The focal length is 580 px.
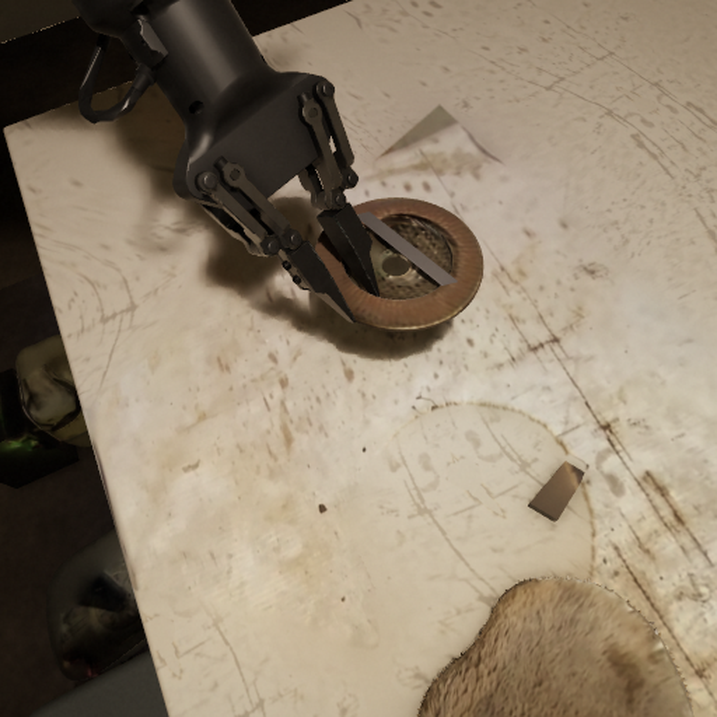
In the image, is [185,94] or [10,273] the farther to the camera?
[10,273]

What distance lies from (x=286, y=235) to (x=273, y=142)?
1.80 inches

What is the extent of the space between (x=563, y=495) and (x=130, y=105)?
34.1 centimetres

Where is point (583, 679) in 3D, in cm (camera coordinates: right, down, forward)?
(12.1, 17.3, 31.1)

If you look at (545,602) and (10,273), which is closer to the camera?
(545,602)

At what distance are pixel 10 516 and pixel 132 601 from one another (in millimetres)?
376

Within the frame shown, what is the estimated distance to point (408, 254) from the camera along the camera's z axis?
356 mm

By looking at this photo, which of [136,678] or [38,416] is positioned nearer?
[136,678]

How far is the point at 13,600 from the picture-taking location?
1163mm

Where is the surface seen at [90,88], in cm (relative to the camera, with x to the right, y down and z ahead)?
(-12.2, -12.3, 26.4)

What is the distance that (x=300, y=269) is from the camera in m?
0.309

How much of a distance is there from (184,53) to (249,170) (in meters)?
0.056

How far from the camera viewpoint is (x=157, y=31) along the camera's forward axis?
0.243 meters

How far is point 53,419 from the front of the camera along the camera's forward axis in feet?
3.627

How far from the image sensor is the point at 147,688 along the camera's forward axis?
0.844m

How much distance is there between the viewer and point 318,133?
0.290 metres

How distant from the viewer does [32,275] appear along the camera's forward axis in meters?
1.513
